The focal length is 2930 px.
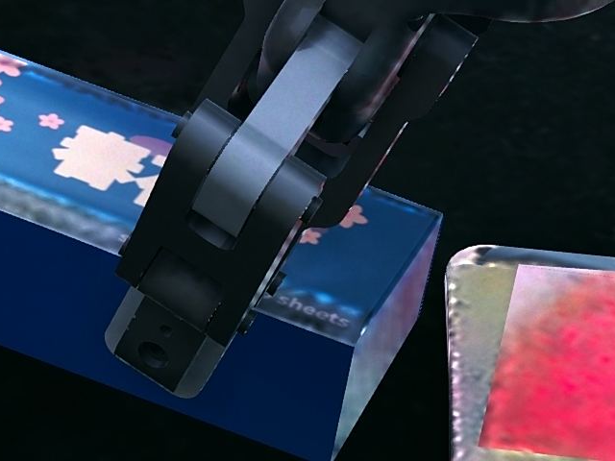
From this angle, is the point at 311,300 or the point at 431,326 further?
the point at 431,326

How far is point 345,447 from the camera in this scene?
0.655 metres

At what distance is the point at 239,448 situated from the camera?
0.651 metres

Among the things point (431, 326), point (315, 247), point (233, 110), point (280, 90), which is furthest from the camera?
point (431, 326)

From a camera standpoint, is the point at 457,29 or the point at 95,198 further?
the point at 95,198

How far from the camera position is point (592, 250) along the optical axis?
71.2cm

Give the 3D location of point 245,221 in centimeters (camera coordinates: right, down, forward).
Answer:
(-1.0, -0.2, 48.9)

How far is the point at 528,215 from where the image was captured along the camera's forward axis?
720 millimetres

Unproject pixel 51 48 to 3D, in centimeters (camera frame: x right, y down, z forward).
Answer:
(-6.6, -4.7, 75.3)

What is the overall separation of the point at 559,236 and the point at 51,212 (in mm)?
181

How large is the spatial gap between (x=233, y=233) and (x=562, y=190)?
24.7cm

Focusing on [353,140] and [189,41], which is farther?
[189,41]

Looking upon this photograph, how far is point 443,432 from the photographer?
26.01 inches

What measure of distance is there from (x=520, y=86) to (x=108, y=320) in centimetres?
21.0

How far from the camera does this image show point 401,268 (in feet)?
1.884

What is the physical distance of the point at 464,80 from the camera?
29.84 inches

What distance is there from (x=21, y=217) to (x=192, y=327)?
0.044 meters

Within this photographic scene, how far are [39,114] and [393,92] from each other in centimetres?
10.8

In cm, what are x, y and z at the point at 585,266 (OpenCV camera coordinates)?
(6.6, 0.9, 69.0)

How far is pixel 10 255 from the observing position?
57.9 centimetres

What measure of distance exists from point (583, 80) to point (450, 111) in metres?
0.039

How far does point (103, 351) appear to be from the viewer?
1.920ft

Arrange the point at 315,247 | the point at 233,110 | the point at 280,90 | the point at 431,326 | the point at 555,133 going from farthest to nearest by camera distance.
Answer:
the point at 555,133
the point at 431,326
the point at 315,247
the point at 233,110
the point at 280,90
